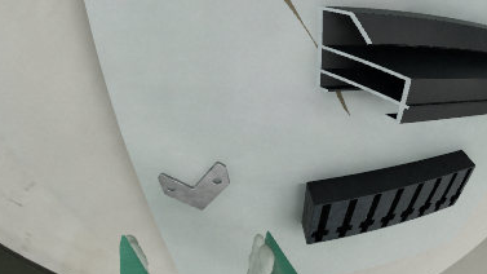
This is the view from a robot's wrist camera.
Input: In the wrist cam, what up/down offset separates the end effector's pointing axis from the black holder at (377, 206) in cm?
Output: Approximately 0.8cm up.
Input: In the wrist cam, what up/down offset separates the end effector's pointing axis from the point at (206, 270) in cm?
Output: Approximately 8.8cm down.
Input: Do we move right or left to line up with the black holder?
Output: Right.
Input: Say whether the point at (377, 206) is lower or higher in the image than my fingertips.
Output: In the image, the point at (377, 206) appears higher than the fingertips.
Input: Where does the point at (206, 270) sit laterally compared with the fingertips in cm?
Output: 0.4cm to the left, roughly.
